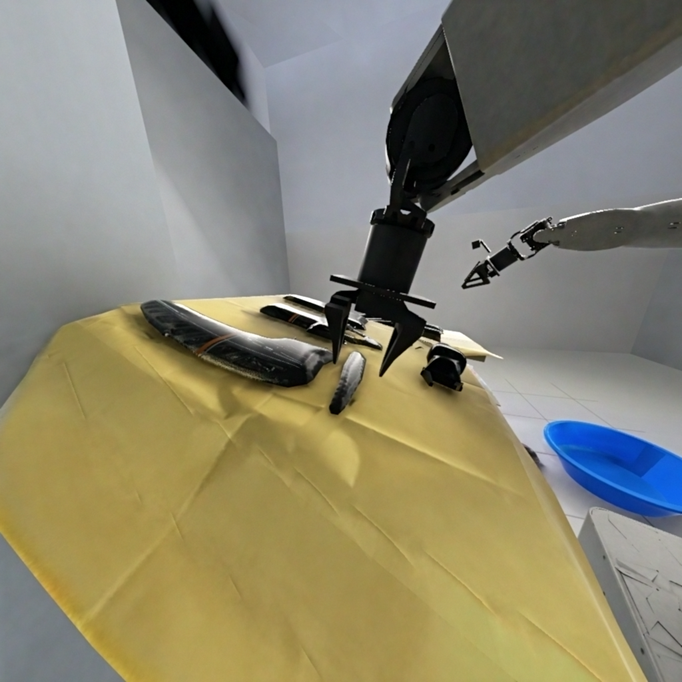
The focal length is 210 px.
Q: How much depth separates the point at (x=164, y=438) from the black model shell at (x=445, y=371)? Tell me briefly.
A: 6.1 inches behind.
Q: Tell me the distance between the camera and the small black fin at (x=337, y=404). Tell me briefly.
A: Approximately 8.1 inches.
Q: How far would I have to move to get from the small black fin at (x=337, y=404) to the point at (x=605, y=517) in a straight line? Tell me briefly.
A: Roughly 39.4 inches.
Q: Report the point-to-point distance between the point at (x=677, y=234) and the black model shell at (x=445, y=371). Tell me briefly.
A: I'd say 25.9 inches.
